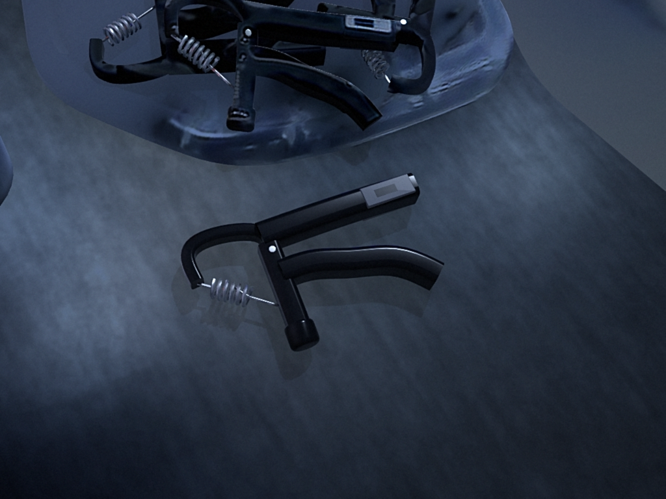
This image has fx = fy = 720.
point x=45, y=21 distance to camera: 472 millimeters
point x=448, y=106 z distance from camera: 489 millimeters
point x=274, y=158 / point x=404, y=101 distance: 97 millimeters
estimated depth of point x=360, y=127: 468 millimeters
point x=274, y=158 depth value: 458 millimeters
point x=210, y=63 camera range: 469 millimeters
